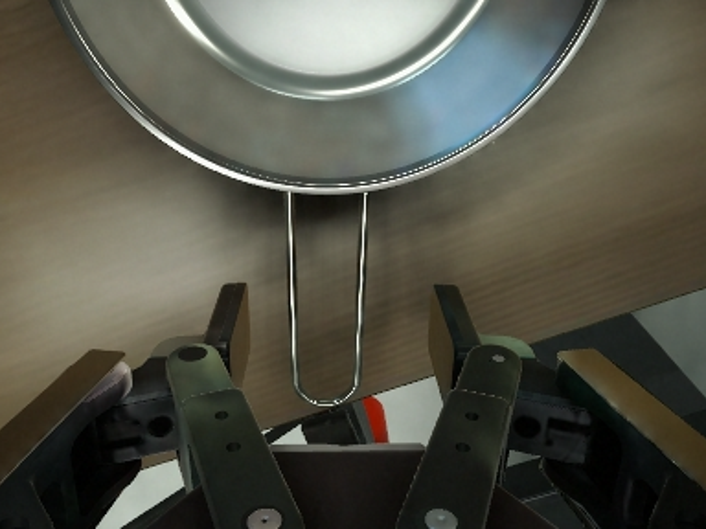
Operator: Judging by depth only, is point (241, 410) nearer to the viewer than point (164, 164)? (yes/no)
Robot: yes
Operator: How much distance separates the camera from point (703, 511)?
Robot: 0.103 meters
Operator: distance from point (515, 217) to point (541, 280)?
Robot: 0.023 meters
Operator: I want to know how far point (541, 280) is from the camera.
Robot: 0.212 meters
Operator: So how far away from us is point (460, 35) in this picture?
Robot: 0.178 meters
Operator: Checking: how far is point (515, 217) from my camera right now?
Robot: 0.203 meters
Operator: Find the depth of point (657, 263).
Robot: 0.210 meters
